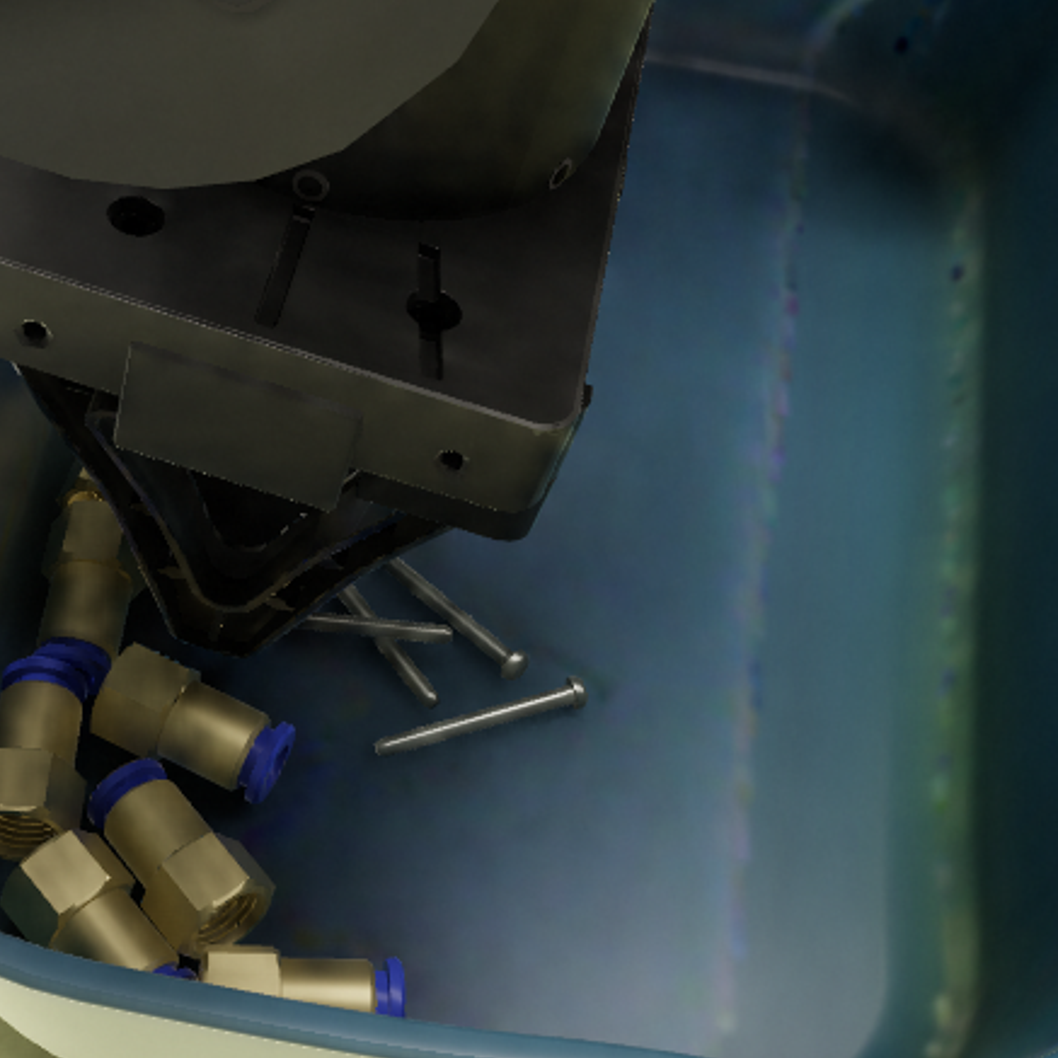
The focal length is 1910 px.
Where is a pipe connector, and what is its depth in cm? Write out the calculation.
Pixel: (168, 715)
Edges: (104, 681), (280, 769)
Size in the image = sqrt((280 - 104)**2 + (769 - 681)**2) = 197 px
Actual size ~ 2.9 cm
Depth = focal length * actual size / size in the image = 1910 * 2.9 / 197 = 28.1 cm
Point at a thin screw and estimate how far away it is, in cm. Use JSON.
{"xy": [405, 577], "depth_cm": 29.8}
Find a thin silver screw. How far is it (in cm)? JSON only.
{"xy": [330, 625], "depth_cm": 29.1}
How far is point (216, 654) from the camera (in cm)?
29.3
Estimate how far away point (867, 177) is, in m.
0.353
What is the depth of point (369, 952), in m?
0.268
